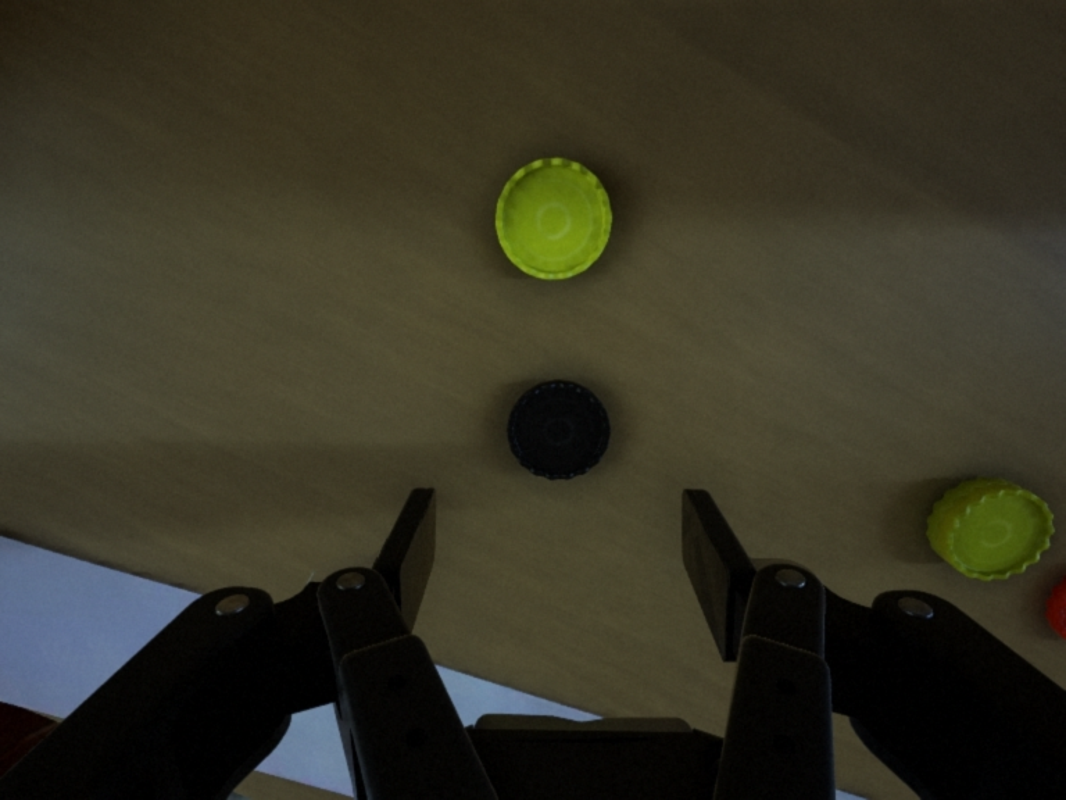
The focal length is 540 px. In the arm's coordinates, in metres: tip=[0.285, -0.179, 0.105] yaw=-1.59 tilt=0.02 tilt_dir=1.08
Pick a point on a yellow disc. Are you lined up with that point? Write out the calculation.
Yellow disc: at (542, 240)
Going straight down, the gripper lands at: (557, 476)
Offset right in the image ≈ -0.005 m
Offset up in the image ≈ 0.072 m
Image right, in the arm's axes = (cos(yaw), sin(yaw)) = (cos(-1.59), sin(-1.59)) = (-0.019, -1.000)
Image up, in the arm's axes = (-sin(yaw), cos(yaw)) = (1.000, -0.019)
Move = offset right · image right + offset up · image up = -0.005 · (-0.019, -1.000) + 0.072 · (1.000, -0.019) = (0.072, 0.004) m
New position = tip + move = (0.285, -0.179) + (0.072, 0.004) = (0.357, -0.175) m
Length of the move = √(0.072² + 0.004²) = 0.072 m
Lined up (within 0.02 m)? 0.072 ≥ 0.02, so no
